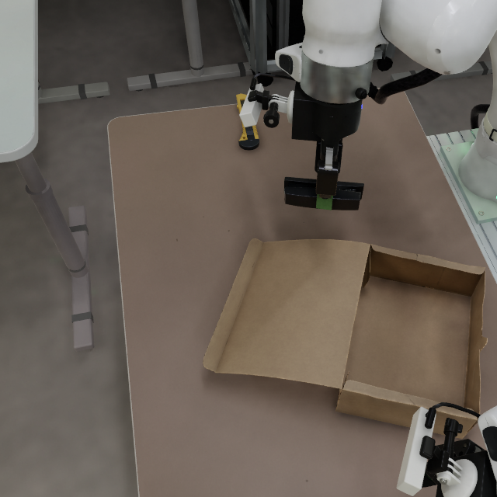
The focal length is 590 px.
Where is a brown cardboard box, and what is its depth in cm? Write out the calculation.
Location: (291, 293)
Edge pixels: (225, 301), (479, 354)
Size in pixels = sqrt((479 - 225)^2 + (354 - 301)^2) = 259 px
True size ≈ 38.8 cm
Depth = focal length * true size / size in pixels = 590 * 38.8 / 259 = 88.4 cm
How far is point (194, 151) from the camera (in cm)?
109.9
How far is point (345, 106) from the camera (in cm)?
73.4
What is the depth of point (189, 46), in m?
2.332
